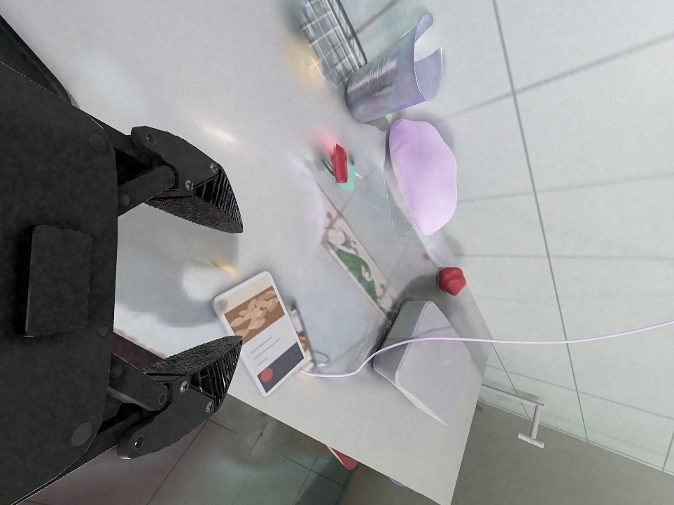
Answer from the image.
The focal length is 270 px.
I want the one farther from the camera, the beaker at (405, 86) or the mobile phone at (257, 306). The beaker, by depth.
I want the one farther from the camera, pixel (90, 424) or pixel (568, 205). Pixel (568, 205), by depth.
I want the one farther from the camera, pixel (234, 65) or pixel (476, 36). Pixel (476, 36), by depth.
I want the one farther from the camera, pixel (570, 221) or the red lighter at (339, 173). Pixel (570, 221), by depth.
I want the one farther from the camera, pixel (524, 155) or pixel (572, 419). Pixel (572, 419), by depth.
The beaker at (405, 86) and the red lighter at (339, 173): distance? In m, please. My estimate is 0.164 m.
